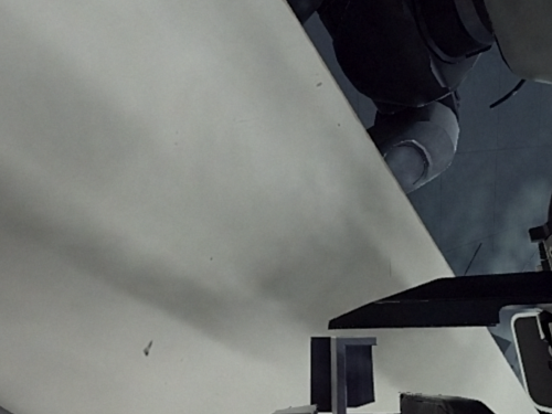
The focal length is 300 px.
How far away does pixel (x=27, y=107) sit from the point where this was shot?
Roughly 5 inches from the viewpoint.
what is distance between pixel (x=53, y=45) and the chute seen at (x=339, y=374)
My estimate is 6 inches.
In this picture, how far from the camera is pixel (x=147, y=45)?
I'd estimate 5 inches.
ok so pixel (x=84, y=89) and the chute seen at (x=339, y=374), which one is further away from the camera in this shot
It's pixel (x=84, y=89).
How long would a straight line from pixel (x=102, y=75) to pixel (x=124, y=133) be?
Straight line: 1 inch.
How far do you reckon pixel (x=125, y=409) is from pixel (x=84, y=89)?
About 6 inches.
